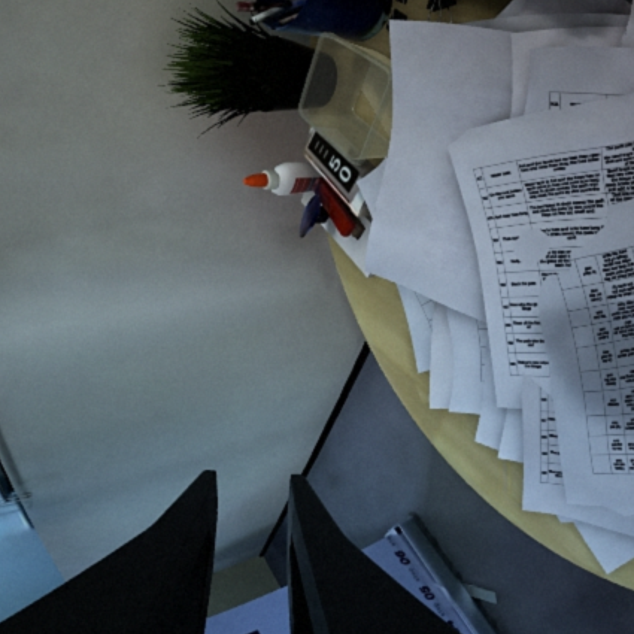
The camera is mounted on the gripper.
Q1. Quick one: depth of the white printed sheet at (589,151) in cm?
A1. 23.9

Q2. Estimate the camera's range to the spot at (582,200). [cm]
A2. 26.2

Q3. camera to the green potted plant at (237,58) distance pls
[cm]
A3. 40.6

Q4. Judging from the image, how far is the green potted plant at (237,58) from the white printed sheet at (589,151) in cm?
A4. 33.0

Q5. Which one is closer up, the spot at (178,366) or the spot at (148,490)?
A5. spot at (178,366)

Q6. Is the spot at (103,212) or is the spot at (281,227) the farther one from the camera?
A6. spot at (281,227)

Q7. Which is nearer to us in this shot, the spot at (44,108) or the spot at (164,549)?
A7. spot at (164,549)

